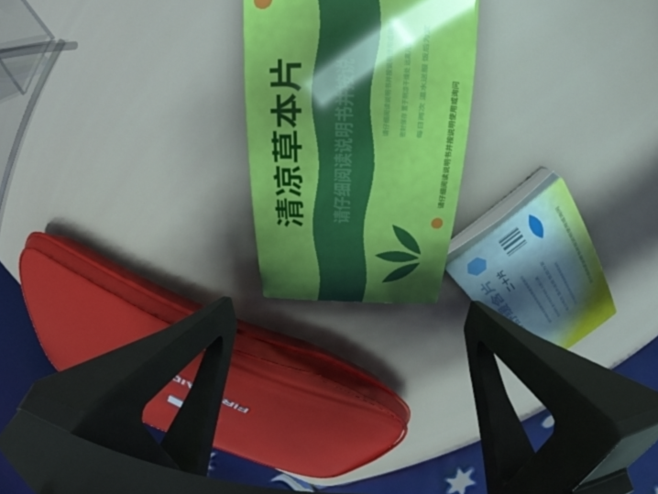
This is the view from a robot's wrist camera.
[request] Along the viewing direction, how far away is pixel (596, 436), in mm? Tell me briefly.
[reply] From the lens, pixel (596, 436) is about 41 millimeters away.
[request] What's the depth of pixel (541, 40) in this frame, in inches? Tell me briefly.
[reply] Pixel (541, 40) sits 3.8 inches from the camera.
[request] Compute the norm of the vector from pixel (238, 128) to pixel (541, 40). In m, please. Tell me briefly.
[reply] Between pixel (238, 128) and pixel (541, 40), the distance is 0.127 meters.
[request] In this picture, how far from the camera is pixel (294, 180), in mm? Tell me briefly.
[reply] The z-distance from the camera to pixel (294, 180) is 115 millimeters.
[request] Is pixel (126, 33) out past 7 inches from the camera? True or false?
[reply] false
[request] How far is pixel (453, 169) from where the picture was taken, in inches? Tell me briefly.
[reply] Pixel (453, 169) sits 4.3 inches from the camera.
